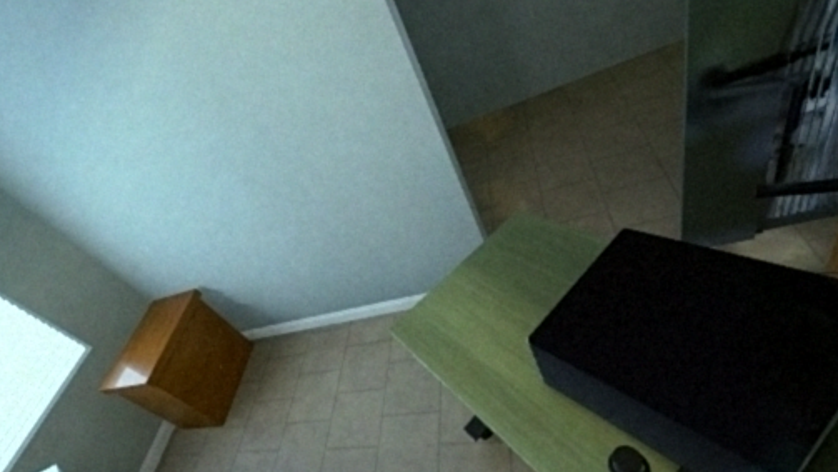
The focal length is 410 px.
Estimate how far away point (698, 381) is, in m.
0.68
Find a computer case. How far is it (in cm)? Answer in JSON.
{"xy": [737, 384], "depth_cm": 65.2}
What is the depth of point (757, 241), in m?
1.75
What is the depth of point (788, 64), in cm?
129.3
